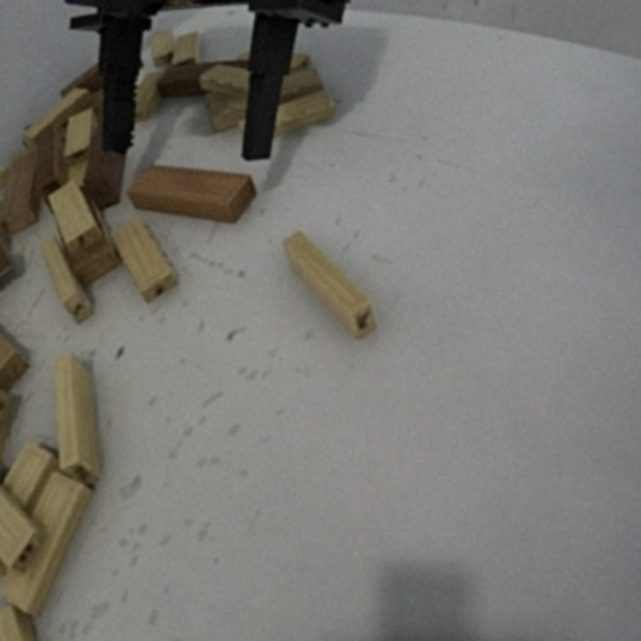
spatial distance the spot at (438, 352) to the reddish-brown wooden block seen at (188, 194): 14.6 centimetres
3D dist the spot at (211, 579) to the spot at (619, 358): 16.1 centimetres
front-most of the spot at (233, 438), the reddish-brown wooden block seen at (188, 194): The spot at (233, 438)
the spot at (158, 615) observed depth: 17.7 centimetres
